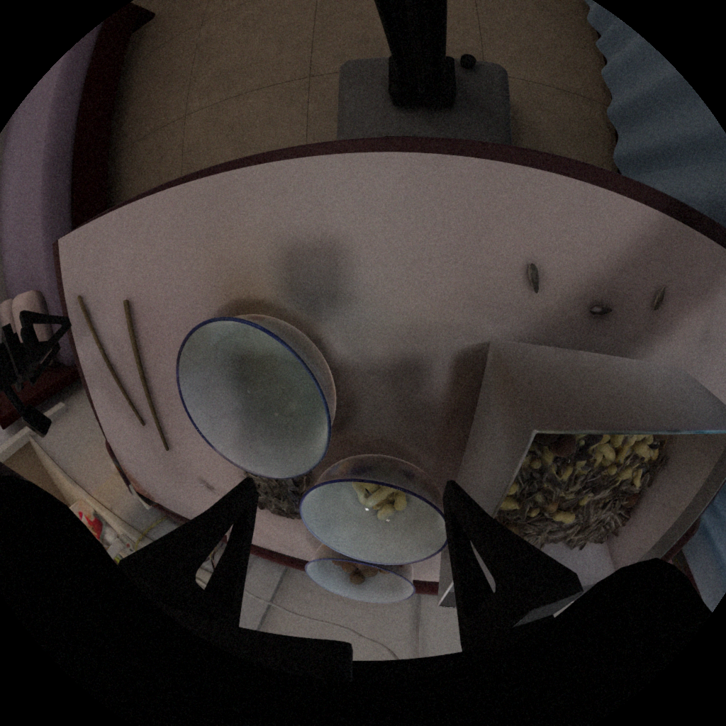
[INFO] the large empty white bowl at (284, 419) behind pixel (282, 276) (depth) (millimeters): 36
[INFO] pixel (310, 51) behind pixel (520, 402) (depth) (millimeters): 498
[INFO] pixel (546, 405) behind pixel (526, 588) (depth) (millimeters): 74
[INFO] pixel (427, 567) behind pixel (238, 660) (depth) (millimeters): 352
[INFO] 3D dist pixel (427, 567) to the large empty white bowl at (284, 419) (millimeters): 318
